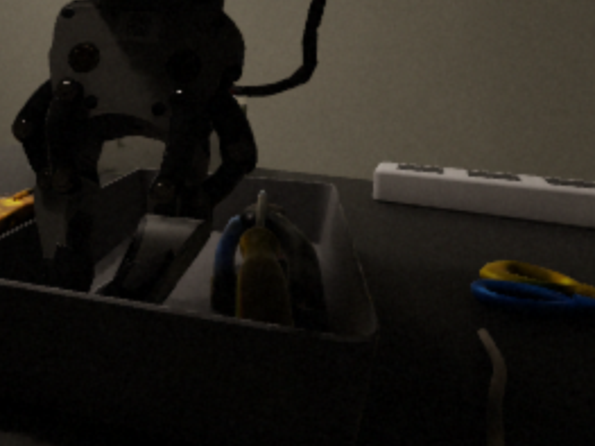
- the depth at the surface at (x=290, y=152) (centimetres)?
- about 162.6 cm
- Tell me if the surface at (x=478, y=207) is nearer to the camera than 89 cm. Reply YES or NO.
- YES
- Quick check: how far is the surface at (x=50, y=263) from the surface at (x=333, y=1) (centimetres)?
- about 148.4 cm
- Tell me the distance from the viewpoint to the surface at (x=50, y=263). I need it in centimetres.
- about 17.5 cm
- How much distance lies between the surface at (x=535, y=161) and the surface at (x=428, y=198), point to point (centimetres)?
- about 112.5 cm
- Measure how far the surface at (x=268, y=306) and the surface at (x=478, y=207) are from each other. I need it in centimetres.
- about 32.8 cm
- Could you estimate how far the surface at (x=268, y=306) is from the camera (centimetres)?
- about 18.7 cm
